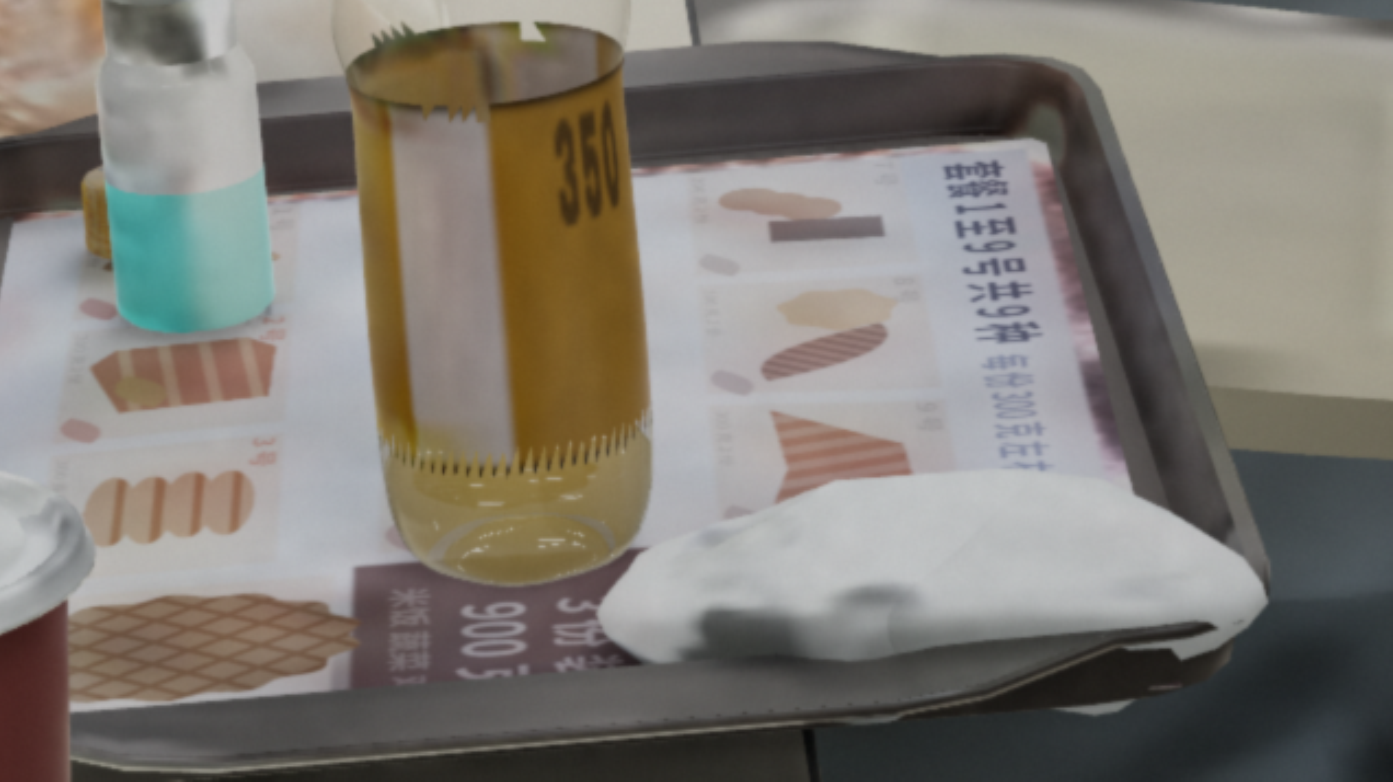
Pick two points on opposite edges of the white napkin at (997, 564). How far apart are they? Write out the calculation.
Physical size ≈ 12.7 cm
Edge pixels: (628, 567), (1245, 562)
Apparent size = √((1245 - 628)² + (567 - 562)²) = 617 px
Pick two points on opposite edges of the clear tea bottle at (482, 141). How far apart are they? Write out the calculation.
Physical size ≈ 5.6 cm
Edge pixels: (355, 156), (626, 125)
Apparent size = √((626 - 355)² + (156 - 125)²) = 273 px
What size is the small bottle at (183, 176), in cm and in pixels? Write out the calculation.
Physical size ≈ 7.7 cm
Edge pixels: (167, 4), (199, 330)
Apparent size = √((199 - 167)² + (330 - 4)²) = 328 px
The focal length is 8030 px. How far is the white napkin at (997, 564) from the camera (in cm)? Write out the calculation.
Distance = focal length × physical size / apparent size = 8030 × 12.7 / 617 = 165.3 cm
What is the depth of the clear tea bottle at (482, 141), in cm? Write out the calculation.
Distance = focal length × physical size / apparent size = 8030 × 5.6 / 273 = 164.7 cm
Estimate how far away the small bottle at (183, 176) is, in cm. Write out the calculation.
Distance = focal length × physical size / apparent size = 8030 × 7.7 / 328 = 188.5 cm
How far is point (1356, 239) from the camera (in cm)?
286.1
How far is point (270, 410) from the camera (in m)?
1.791
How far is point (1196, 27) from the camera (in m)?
3.098
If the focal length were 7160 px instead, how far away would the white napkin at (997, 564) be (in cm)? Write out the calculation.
Distance = focal length × physical size / apparent size = 7160 × 12.7 / 617 = 147.4 cm
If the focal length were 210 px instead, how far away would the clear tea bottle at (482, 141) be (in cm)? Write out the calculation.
Distance = focal length × physical size / apparent size = 210 × 5.6 / 273 = 4.3 cm
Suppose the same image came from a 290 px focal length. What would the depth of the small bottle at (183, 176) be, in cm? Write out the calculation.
Distance = focal length × physical size / apparent size = 290 × 7.7 / 328 = 6.8 cm
